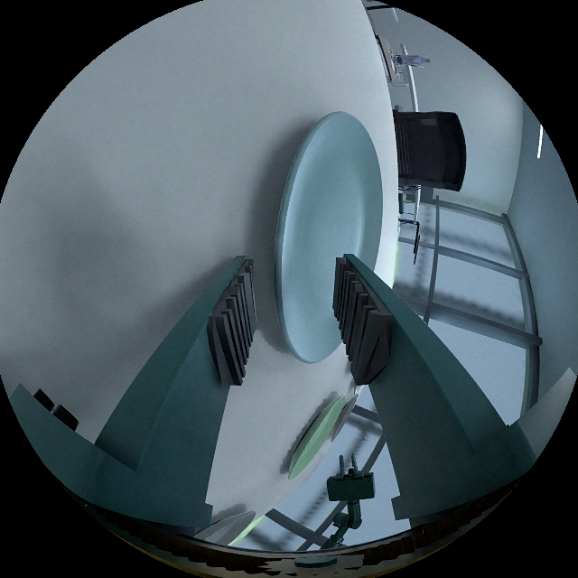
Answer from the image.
Compute the depth of the teal plate @ x=336, y=213 in camera coordinates.
A) 55.1 cm B) 21.6 cm C) 34.5 cm D) 13.6 cm
=> D
Camera-to-green plate @ x=303, y=460 range?
A) 21.0 cm B) 30.1 cm C) 43.0 cm D) 61.6 cm
=> B
please estimate depth for the spot at pixel x=446, y=436
I need it in centimeters.
=> 1.7 cm
Which of these is closer to the viewer: the spot at pixel x=301, y=336 or the spot at pixel x=418, y=172?
A) the spot at pixel x=418, y=172 B) the spot at pixel x=301, y=336
=> B
